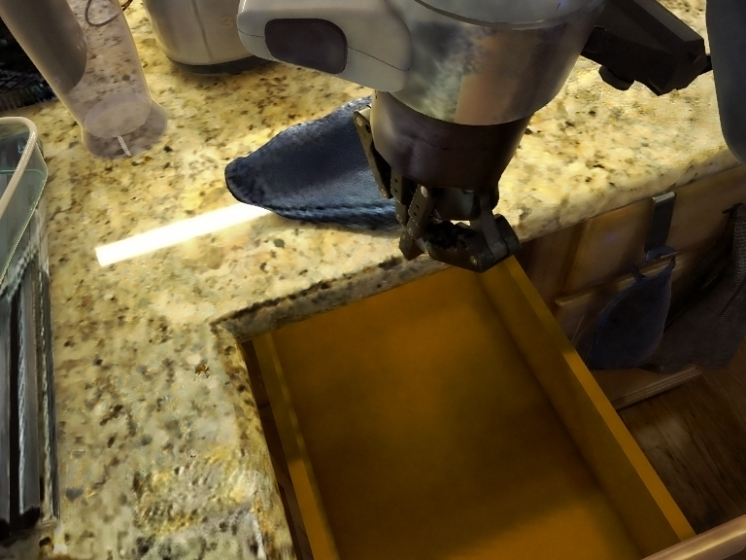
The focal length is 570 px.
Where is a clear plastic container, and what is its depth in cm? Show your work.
Location: (101, 38)
Opposite edges: (52, 88), (132, 36)
Span in the image = √((132 - 52)² + (88 - 36)²) = 95 px
True span ≈ 8.6 cm
Distance = focal length × true span / span in the image = 570 × 8.6 / 95 = 51.6 cm
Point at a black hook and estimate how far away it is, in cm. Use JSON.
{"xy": [658, 220], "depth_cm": 58.2}
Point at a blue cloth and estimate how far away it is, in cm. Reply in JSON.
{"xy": [634, 337], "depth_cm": 73.4}
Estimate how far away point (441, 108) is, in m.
0.21
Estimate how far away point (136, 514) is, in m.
0.38
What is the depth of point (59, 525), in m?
0.38
